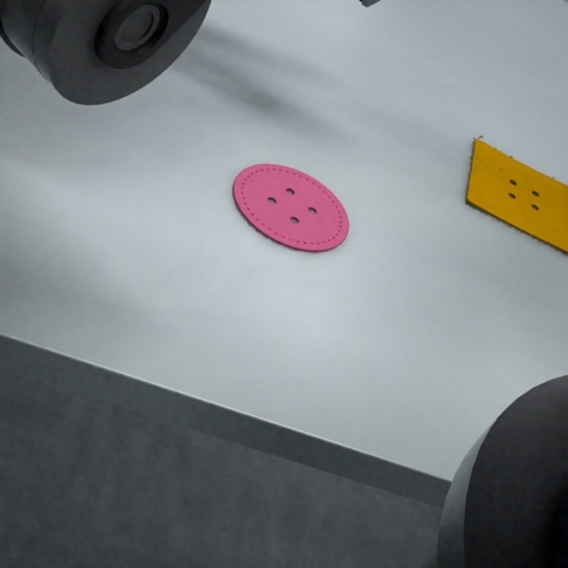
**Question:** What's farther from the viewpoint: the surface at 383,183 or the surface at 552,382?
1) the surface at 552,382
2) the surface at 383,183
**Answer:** 2)

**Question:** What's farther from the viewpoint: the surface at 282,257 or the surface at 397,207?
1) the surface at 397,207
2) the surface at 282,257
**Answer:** 1)

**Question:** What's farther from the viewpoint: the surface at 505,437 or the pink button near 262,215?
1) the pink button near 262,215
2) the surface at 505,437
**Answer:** 1)

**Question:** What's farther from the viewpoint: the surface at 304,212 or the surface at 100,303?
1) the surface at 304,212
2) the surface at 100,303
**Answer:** 1)

